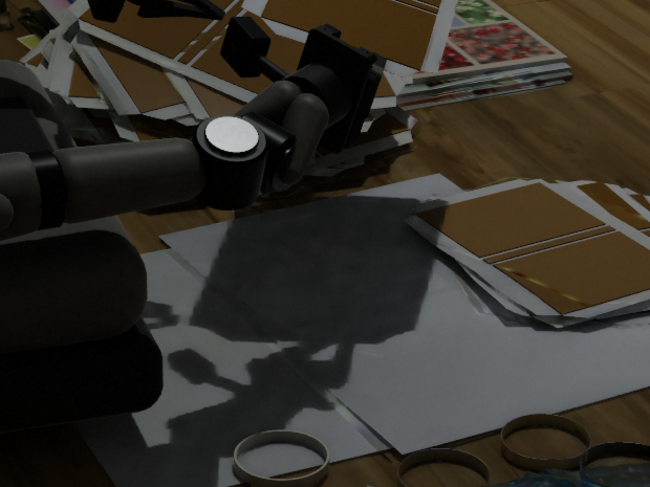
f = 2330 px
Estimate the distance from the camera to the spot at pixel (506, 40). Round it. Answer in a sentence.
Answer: From the viewpoint of this photo, the spot at pixel (506, 40) is 2.8 meters away.
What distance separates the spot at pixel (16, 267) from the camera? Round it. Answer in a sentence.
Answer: The estimated depth of the spot at pixel (16, 267) from the camera is 1.9 meters.
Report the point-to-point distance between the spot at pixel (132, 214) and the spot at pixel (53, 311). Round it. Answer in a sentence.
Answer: The estimated distance from the spot at pixel (53, 311) to the spot at pixel (132, 214) is 0.5 meters.
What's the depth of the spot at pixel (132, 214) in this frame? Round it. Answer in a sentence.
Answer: The distance between the camera and the spot at pixel (132, 214) comes out to 2.4 meters.
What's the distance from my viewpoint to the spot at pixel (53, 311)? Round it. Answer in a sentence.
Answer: The spot at pixel (53, 311) is at a depth of 1.9 meters.
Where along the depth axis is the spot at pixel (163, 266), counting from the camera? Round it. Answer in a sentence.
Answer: The distance from the camera to the spot at pixel (163, 266) is 2.3 meters.
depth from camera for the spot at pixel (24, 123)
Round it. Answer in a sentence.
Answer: Relative to the camera, the spot at pixel (24, 123) sits at a depth of 2.1 meters.
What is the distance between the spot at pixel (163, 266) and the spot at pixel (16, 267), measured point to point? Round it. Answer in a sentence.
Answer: The spot at pixel (163, 266) and the spot at pixel (16, 267) sit about 0.4 meters from each other.
